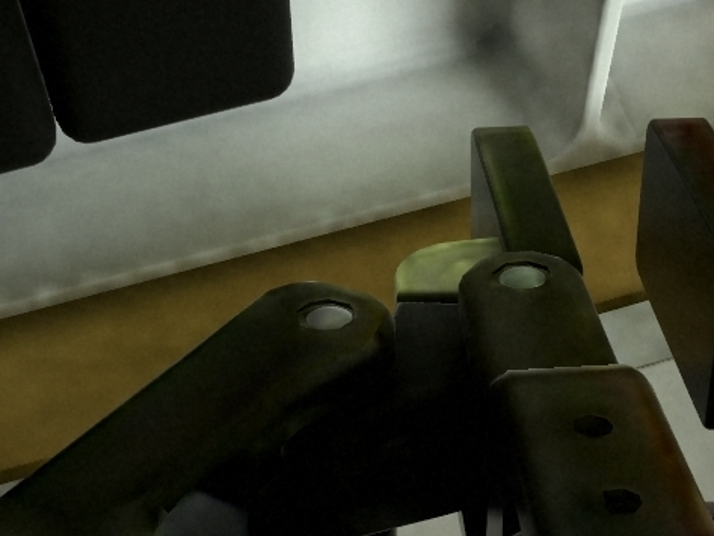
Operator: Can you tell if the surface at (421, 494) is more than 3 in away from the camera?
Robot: Yes.
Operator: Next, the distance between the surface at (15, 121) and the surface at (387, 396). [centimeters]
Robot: 17.2
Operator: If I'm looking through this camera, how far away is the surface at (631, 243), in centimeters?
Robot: 31.4
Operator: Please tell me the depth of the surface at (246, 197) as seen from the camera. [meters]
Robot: 0.307
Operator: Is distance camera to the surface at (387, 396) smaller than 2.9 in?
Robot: No.
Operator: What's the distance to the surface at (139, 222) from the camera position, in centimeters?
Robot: 30.3
